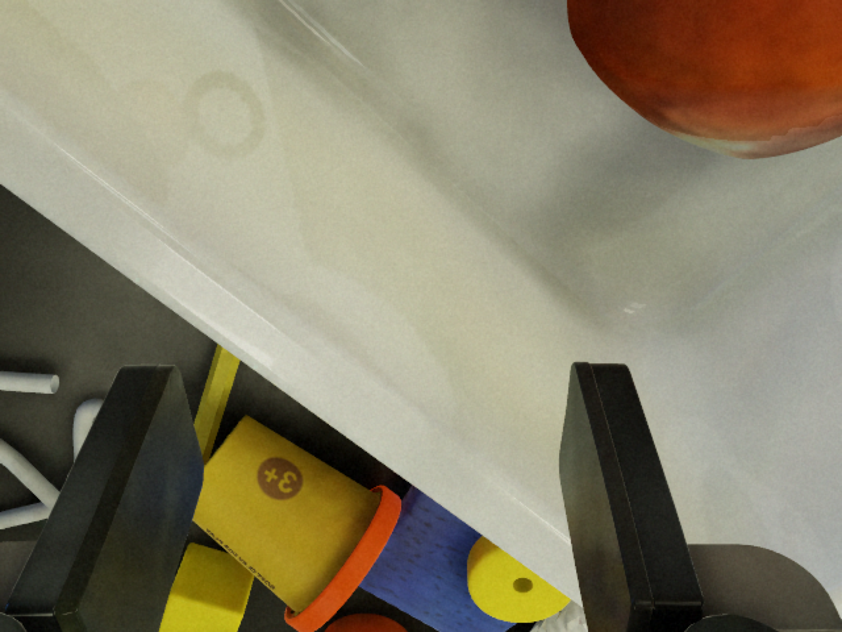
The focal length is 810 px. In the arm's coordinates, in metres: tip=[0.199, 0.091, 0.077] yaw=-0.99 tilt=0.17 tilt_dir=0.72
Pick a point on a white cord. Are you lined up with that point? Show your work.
White cord: pixel (51, 495)
Spot straight below the gripper: (411, 159)
Error right in the image ≈ -0.121 m
Error up in the image ≈ -0.115 m
Image right, in the arm's axes = (cos(yaw), sin(yaw)) = (cos(-0.99), sin(-0.99)) = (0.549, -0.836)
Image up, in the arm's axes = (-sin(yaw), cos(yaw)) = (0.836, 0.549)
Move = error right * image right + error up * image up = -0.121 * (0.549, -0.836) + (-0.115) * (0.836, 0.549) = (-0.163, 0.038) m
Goal = tip + move = (0.199, 0.091) + (-0.163, 0.038) = (0.036, 0.129) m
Distance to move = sqrt((-0.163)^2 + 0.038^2) = 0.167 m
Lined up (within 0.02 m)? 0.167 >= 0.02, so no
